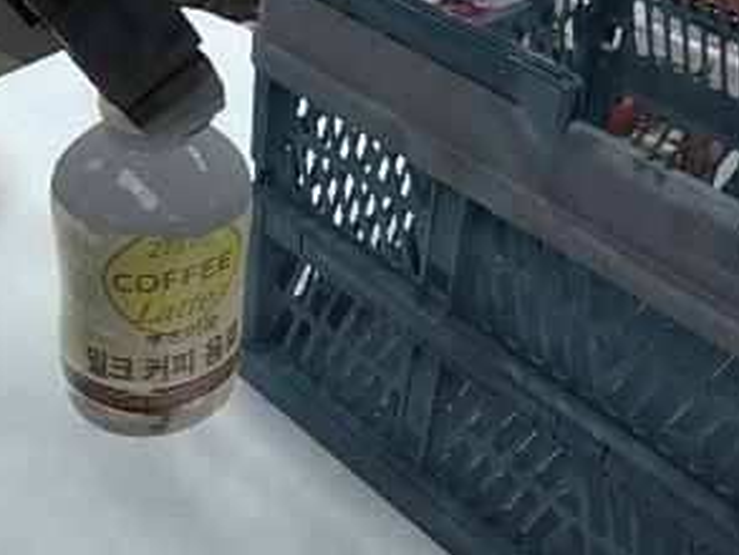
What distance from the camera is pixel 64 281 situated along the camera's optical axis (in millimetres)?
392

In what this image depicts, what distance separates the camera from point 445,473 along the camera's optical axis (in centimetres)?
66.3

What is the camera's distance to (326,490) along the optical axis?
2.138ft

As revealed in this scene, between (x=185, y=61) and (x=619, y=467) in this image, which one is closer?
(x=185, y=61)

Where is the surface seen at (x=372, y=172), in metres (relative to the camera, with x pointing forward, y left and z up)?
(0.578, -0.001, 0.047)

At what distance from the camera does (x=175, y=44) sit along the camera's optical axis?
1.037ft

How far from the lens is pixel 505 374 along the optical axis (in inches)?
21.93

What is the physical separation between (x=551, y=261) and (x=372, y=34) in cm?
31.7

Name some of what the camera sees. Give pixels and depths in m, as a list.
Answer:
- bottle (150,298): 0.381 m
- dark teal basket (699,528): 0.509 m

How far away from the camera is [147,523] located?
0.622 meters

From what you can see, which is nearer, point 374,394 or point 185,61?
point 185,61

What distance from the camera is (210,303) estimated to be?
1.300ft

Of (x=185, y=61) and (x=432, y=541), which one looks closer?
(x=185, y=61)

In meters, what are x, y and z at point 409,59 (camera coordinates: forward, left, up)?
(0.525, -0.016, 0.089)

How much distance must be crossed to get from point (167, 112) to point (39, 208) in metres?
0.516

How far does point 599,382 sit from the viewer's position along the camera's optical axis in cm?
52.6

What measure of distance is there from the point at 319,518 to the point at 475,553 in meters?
0.079

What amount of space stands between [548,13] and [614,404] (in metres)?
0.226
